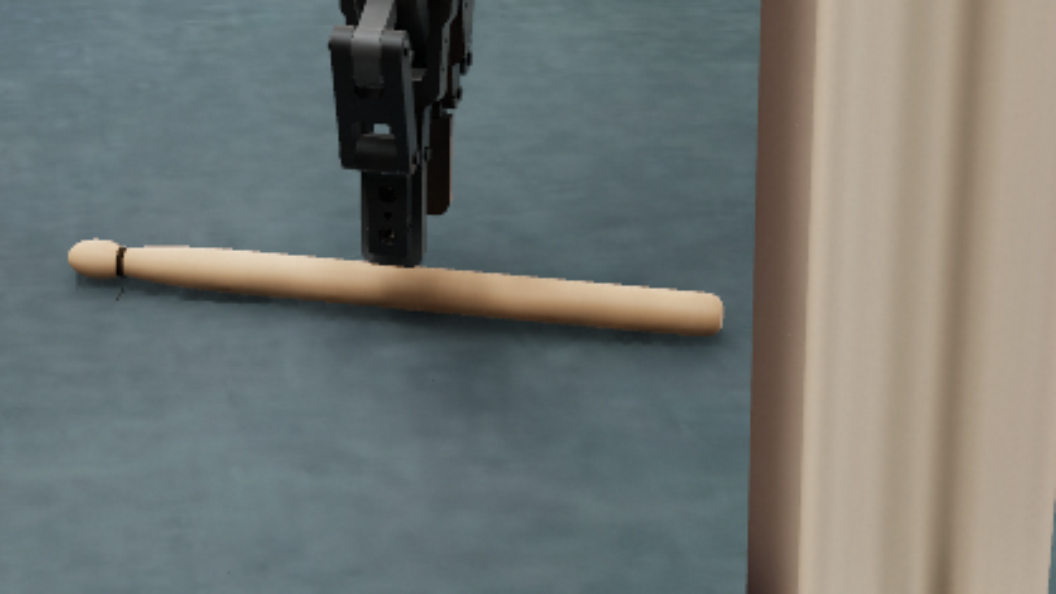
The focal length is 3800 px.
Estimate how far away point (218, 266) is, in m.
1.370
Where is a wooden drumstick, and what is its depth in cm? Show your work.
Position in the image: (269, 269)
Opposite edges: (68, 257), (722, 316)
Size in the image = √((722 - 68)² + (316 - 257)²) = 657 px
True size ≈ 23.9 cm
Distance = focal length · true size / size in the image = 3800 · 23.9 / 657 = 138.2 cm
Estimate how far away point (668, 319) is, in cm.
134.6
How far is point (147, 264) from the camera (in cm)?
137.5
